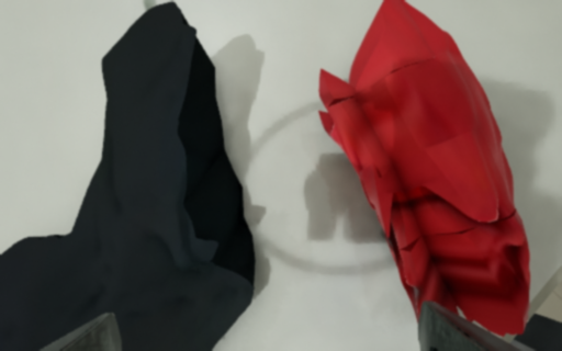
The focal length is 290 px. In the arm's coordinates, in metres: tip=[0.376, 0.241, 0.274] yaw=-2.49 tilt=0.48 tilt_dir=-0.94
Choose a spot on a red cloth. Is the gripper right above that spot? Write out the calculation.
Red cloth: pixel (434, 163)
Going straight down, the gripper lands at: (271, 257)
Error right in the picture ~ 0.110 m
Error up in the picture ~ 0.066 m
Picture right, in the arm's axes = (cos(yaw), sin(yaw)) = (cos(-2.49), sin(-2.49)) = (-0.795, -0.606)
Picture up, in the arm's axes = (-sin(yaw), cos(yaw)) = (0.606, -0.795)
Move = error right * picture right + error up * picture up = 0.110 * (-0.795, -0.606) + 0.066 * (0.606, -0.795) = (-0.047, -0.119) m
Goal = tip + move = (0.376, 0.241) + (-0.047, -0.119) = (0.329, 0.122) m
Length of the move = sqrt((-0.047)**2 + (-0.119)**2) = 0.128 m
Lined up (within 0.02 m)? 0.128 >= 0.02, so no
